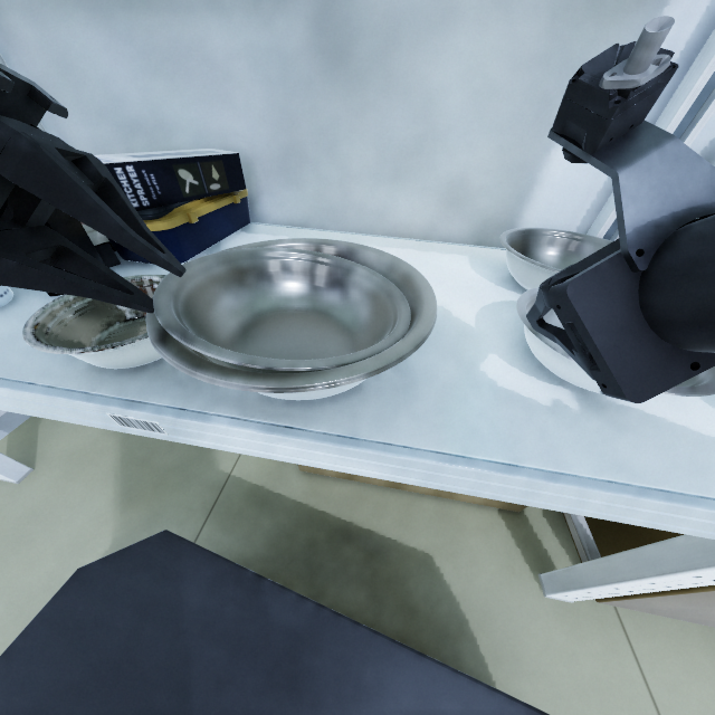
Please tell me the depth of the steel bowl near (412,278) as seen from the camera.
26.7cm
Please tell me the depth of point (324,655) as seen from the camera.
25.4cm
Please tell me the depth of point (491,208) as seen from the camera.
51.4cm
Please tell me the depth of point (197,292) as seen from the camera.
23.9cm
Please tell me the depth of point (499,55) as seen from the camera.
38.3cm
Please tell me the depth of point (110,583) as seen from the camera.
28.5cm
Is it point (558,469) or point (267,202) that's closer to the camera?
point (558,469)
